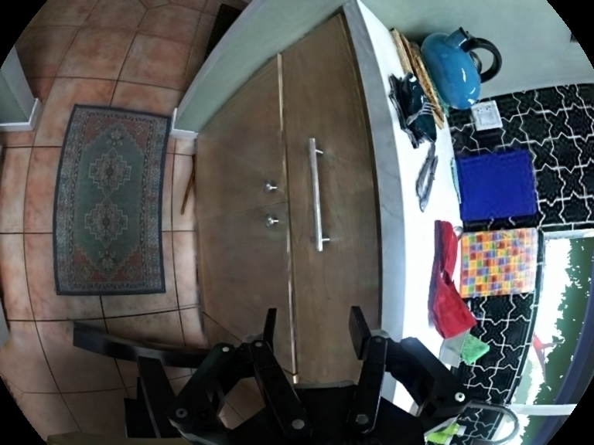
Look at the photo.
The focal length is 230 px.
**The blue board @ <513, 191> and the blue kettle @ <462, 73>: distance? Use inches. Reply in plain English.**
The blue kettle @ <462, 73> lies at a distance from the blue board @ <513, 191> of about 19.8 inches.

**the depth at the blue kettle @ <462, 73>? Use inches. Reply in plain English.**
From where the picture was taken, the blue kettle @ <462, 73> is about 12.7 inches away.

**What's nearer the camera in this picture, the colorful checkered board @ <513, 266> or the red cloth @ <448, 315>? Reply in plain English.**
Measured from the camera, the closer of the colorful checkered board @ <513, 266> and the red cloth @ <448, 315> is the red cloth.

